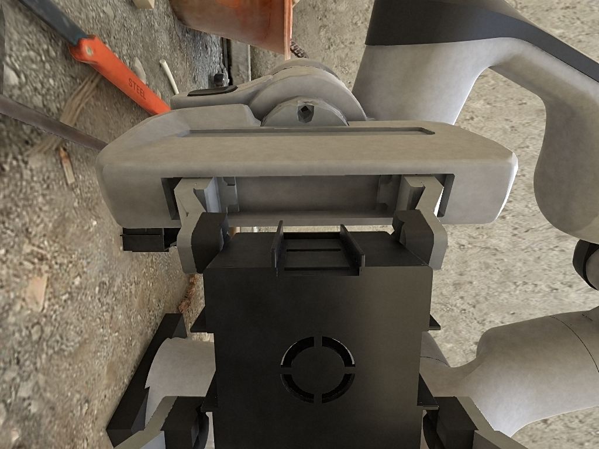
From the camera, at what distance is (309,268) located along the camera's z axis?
3.76 inches

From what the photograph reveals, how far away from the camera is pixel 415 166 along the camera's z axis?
14.7 cm

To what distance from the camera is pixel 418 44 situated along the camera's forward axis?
23.5 cm

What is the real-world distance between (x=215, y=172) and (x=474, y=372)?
38.5cm

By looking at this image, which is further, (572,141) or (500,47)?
(572,141)

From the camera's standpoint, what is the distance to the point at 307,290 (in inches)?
3.62

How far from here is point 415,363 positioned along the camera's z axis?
0.10 metres

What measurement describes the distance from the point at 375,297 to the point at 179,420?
73mm

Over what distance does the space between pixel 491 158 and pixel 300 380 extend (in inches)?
4.96

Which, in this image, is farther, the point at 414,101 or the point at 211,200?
the point at 414,101

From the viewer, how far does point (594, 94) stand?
10.31 inches

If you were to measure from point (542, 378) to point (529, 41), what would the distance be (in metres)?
0.35

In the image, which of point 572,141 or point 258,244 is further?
point 572,141

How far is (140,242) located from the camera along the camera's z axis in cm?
36.8

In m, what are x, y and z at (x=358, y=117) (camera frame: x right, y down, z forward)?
(0.037, -0.068, 0.208)

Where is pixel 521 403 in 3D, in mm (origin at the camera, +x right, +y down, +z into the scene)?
(249, 201, 367)

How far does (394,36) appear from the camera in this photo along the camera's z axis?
24.1cm
